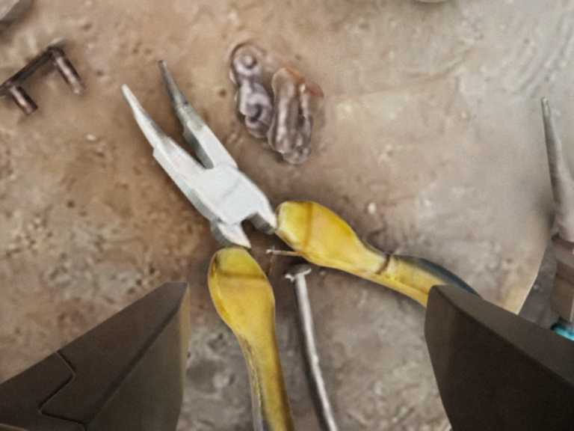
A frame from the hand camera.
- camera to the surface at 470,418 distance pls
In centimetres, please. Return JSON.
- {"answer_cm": 9.3}
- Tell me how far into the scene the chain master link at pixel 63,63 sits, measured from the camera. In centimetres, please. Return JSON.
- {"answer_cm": 14.7}
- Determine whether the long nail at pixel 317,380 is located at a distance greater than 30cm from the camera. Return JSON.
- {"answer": false}
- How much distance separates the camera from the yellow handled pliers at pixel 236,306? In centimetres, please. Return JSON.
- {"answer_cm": 14.1}
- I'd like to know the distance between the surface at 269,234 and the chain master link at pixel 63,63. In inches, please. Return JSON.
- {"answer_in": 2.6}
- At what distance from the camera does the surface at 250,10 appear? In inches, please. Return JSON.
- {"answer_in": 6.2}
